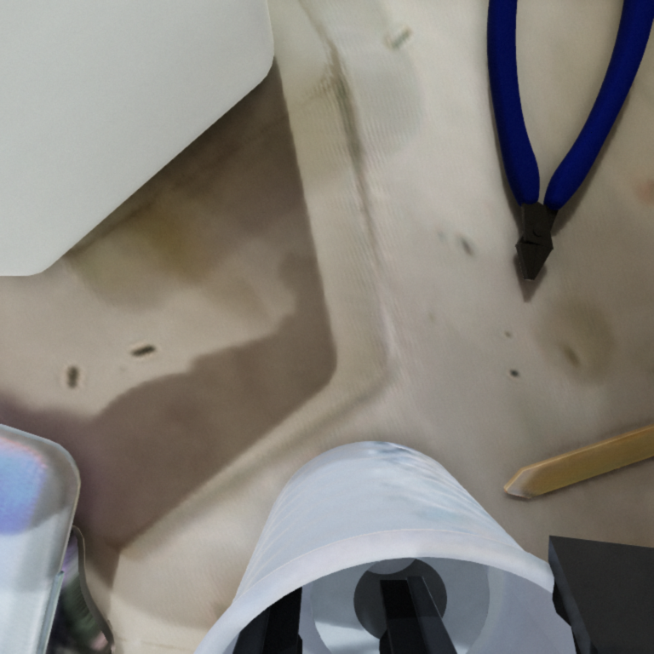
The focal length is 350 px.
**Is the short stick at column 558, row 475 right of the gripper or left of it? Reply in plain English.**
Right, that's it.

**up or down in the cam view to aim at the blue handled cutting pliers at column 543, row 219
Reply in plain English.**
Up, in its own frame.

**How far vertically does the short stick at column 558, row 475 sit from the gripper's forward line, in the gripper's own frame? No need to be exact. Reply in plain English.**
A correction of 1 inch up.

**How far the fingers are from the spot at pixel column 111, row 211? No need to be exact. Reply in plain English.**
I estimate 6 inches.

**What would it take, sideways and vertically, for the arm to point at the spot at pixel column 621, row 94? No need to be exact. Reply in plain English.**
Move the gripper 4 inches to the right and 6 inches up.

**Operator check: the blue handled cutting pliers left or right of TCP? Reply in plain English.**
Easy: right.

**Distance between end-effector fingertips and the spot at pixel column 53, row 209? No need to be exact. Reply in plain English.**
roughly 6 inches

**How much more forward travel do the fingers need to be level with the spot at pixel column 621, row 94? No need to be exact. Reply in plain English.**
1 inch.

